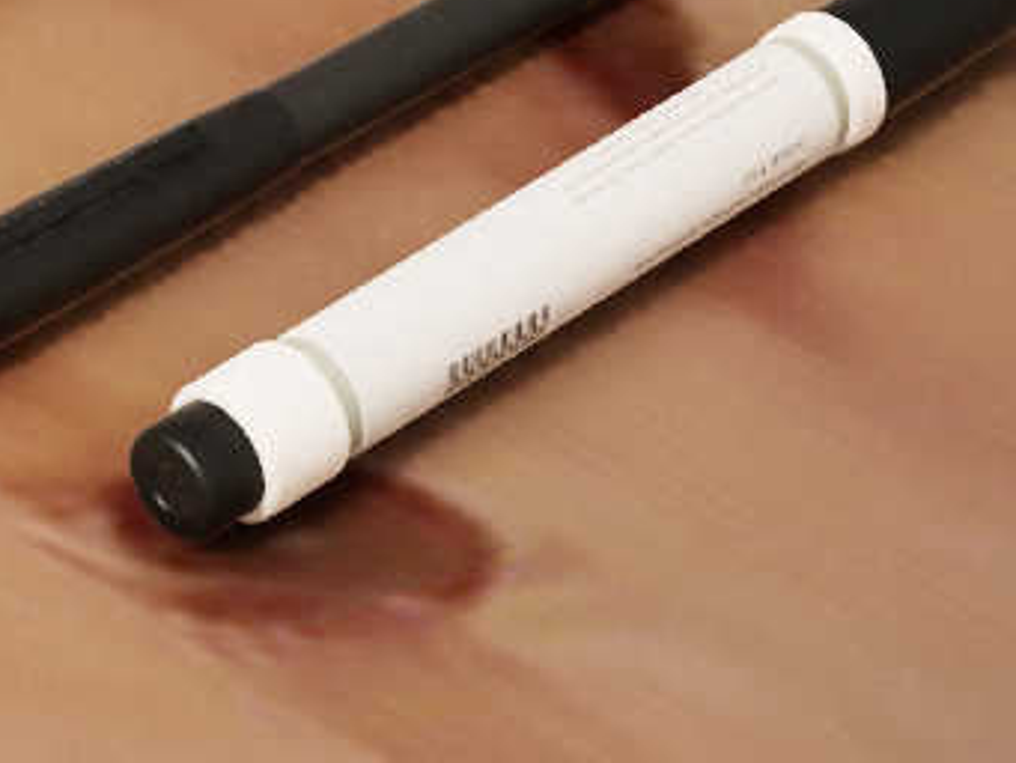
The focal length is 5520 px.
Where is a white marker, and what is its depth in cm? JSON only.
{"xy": [525, 290], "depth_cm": 61.8}
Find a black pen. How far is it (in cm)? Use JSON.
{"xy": [37, 245], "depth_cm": 62.4}
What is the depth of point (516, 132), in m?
0.663
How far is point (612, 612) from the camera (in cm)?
59.5
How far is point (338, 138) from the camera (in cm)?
65.3
